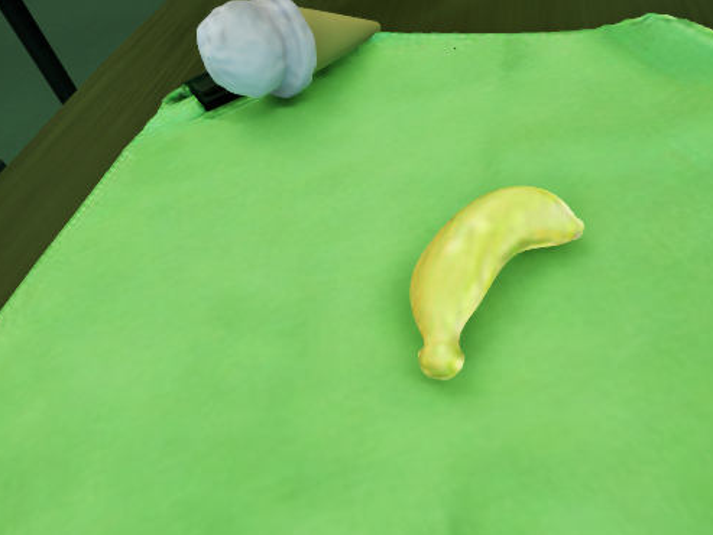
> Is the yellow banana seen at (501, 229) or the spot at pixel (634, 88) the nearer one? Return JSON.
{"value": "yellow banana seen at (501, 229)"}
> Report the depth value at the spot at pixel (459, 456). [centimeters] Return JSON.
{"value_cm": 12.1}
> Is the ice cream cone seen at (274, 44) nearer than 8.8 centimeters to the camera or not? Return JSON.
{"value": false}
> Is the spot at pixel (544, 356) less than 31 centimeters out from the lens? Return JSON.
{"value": true}
